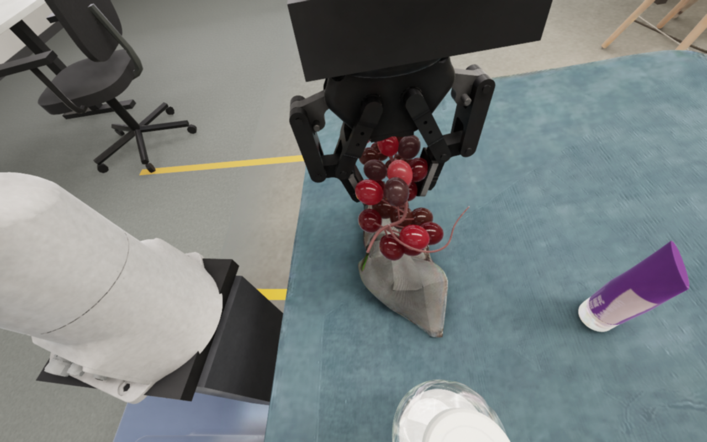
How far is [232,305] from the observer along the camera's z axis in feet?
1.343

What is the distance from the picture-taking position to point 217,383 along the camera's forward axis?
377 millimetres

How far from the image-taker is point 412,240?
213mm

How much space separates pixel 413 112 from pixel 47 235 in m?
0.269

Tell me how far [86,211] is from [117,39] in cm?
182.6

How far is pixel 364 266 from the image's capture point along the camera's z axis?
35.0 cm

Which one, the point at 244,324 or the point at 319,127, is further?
the point at 244,324

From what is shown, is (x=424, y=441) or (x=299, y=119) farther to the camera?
(x=299, y=119)

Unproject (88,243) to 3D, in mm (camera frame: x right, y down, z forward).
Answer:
(-213, 18, 245)

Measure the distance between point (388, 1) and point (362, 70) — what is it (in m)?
0.023

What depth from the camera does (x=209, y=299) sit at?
0.375 m

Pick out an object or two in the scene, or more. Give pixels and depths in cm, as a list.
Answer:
- grapes (412, 225): 21.8 cm

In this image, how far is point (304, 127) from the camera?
20.2 centimetres

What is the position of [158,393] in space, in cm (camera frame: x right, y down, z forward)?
(-21.7, 19.1, 33.8)

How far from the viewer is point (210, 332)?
1.206 feet

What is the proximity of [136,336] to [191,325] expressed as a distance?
55 millimetres

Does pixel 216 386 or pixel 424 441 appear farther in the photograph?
pixel 216 386

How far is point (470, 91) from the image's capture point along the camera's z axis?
0.671 feet
